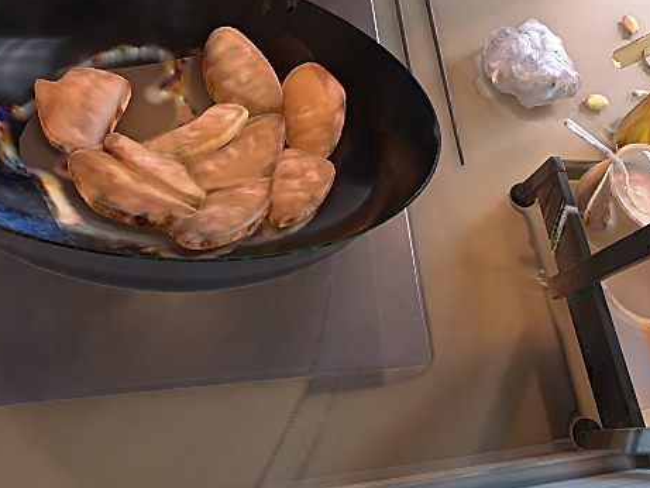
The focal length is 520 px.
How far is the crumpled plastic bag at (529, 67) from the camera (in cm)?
52.6
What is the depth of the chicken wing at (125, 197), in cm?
32.7
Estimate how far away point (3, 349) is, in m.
0.345
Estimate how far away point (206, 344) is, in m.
0.374
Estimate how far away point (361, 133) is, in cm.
38.1
